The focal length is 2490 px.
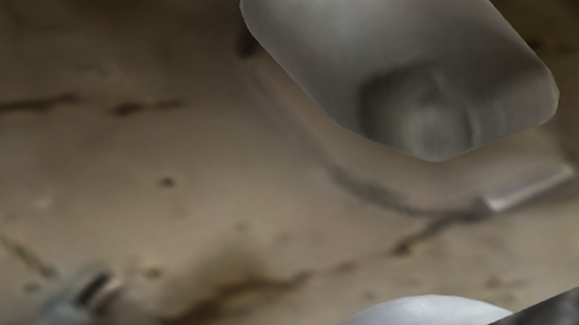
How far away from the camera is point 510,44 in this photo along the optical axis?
564 millimetres

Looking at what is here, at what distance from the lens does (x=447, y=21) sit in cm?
56.0

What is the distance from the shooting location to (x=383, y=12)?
0.561m

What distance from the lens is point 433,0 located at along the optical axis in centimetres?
56.4

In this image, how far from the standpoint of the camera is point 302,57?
56.9 centimetres

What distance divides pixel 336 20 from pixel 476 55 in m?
0.033

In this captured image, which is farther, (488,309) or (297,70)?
(297,70)

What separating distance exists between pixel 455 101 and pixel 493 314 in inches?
2.50

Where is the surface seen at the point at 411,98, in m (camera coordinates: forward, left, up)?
(0.556, -0.027, 0.014)

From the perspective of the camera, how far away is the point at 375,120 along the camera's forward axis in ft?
1.847

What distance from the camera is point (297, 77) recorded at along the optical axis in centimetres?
57.7

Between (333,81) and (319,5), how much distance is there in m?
0.018

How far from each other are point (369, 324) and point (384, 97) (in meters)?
0.068

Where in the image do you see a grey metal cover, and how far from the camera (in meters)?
(411, 84), 0.555 meters

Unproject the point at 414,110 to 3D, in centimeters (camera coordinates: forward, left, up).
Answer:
(55.6, -2.8, 1.2)

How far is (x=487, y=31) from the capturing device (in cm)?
56.2

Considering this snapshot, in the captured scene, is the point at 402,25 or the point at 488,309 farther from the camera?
the point at 402,25
